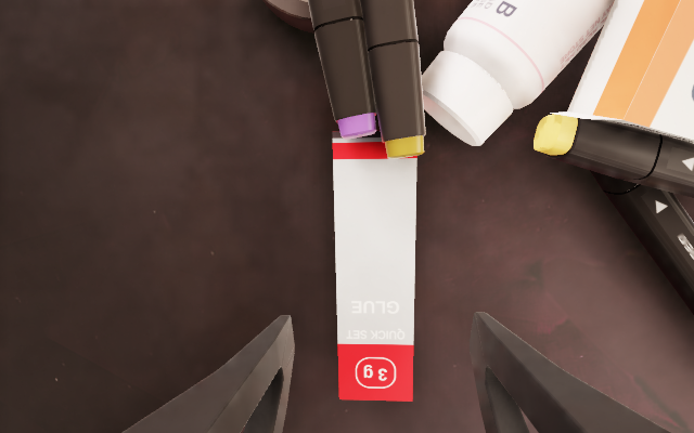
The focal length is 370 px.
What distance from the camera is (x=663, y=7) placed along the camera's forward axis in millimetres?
85

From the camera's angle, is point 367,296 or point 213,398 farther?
point 367,296

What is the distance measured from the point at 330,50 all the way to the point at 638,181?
0.321 ft

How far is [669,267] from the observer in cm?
13.1

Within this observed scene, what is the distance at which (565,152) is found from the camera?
103mm

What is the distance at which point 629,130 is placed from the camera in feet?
0.336

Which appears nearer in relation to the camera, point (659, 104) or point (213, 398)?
point (213, 398)

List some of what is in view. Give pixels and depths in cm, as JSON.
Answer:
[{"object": "black marker", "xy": [392, 95], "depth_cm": 10.1}]

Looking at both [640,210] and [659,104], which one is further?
[640,210]

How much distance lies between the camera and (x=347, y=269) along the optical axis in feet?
0.406

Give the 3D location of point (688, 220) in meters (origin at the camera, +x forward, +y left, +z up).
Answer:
(0.124, -0.113, -0.001)

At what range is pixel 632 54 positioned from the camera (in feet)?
0.297

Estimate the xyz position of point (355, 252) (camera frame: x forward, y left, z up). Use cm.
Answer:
(12.2, -0.3, -1.2)

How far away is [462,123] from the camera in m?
0.107

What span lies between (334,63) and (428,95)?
0.096 ft

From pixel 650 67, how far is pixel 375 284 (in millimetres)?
91

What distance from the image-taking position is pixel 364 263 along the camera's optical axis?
0.123 metres

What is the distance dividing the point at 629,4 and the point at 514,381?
0.097m
